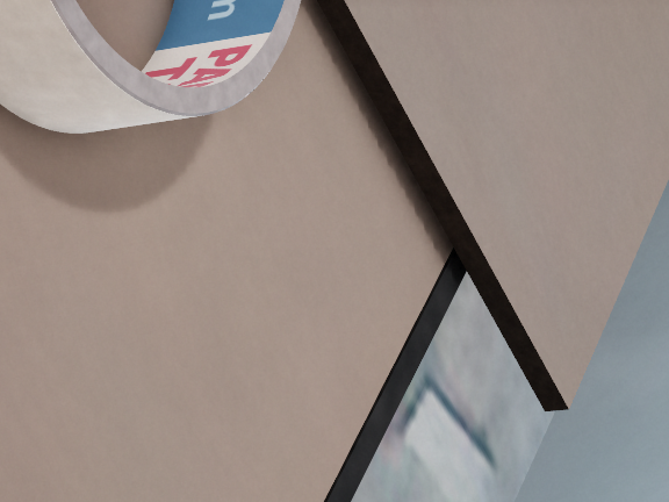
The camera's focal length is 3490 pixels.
**Question:** How far do you reckon pixel [560, 350] is from pixel [113, 65]? Measure in centimeters. Tell me briefly.
**Answer:** Straight-line distance, pixel [560, 350] to pixel [113, 65]: 16.9 cm.

**Question:** I want the one farther from the camera, pixel [474, 278] or pixel [113, 65]. Tell me briefly.
**Answer:** Of pixel [474, 278] and pixel [113, 65], the one sitting further away is pixel [474, 278].

**Question:** Pixel [575, 27] vs pixel [214, 470]: is the first one farther from the camera? Return a boolean.
**Answer:** true

**Question:** What depth would a depth sensor at the camera report for pixel [347, 33]? Measure in centimeters. Tell me briefly.
**Answer:** From the lens, pixel [347, 33] is about 64.2 cm away.

